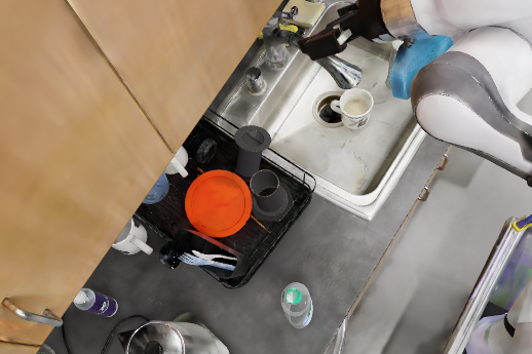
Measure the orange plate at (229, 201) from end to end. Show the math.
True span ≈ 15.6 cm
Edge pixels: (218, 170), (218, 237)
Span in pixels = 237 - 170 = 67 px
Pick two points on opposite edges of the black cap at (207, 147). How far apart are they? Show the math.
True span ≈ 6.3 cm
Edge pixels: (200, 162), (212, 139)
Span in pixels = sqrt((212 - 200)^2 + (162 - 139)^2) = 26 px
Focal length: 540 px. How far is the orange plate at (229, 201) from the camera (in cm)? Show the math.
Depth = focal length * true span / span in pixels = 540 * 15.6 / 67 = 125.7 cm
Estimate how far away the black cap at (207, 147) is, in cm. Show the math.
Depth = focal length * true span / span in pixels = 540 * 6.3 / 26 = 130.8 cm
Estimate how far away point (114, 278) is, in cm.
133.6
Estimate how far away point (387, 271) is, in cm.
206.1
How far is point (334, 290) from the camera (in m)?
1.23
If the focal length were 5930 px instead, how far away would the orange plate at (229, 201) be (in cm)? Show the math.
Depth = focal length * true span / span in pixels = 5930 * 15.6 / 67 = 1380.7 cm
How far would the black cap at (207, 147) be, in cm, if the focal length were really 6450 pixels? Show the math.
Depth = focal length * true span / span in pixels = 6450 * 6.3 / 26 = 1562.9 cm
